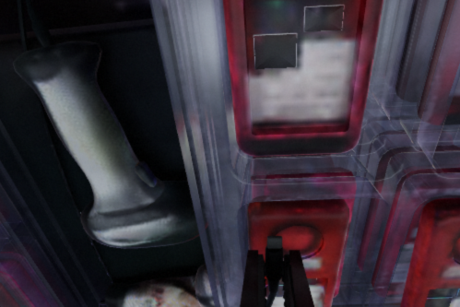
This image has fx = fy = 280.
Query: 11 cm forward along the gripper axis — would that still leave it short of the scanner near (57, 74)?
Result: nope
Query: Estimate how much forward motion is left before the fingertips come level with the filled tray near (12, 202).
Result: 8.6 cm
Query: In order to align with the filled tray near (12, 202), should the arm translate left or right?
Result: left
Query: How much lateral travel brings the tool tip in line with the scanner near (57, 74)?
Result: left 11.9 cm
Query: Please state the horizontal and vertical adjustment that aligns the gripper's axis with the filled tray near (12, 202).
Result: left 19.0 cm, then down 3.1 cm
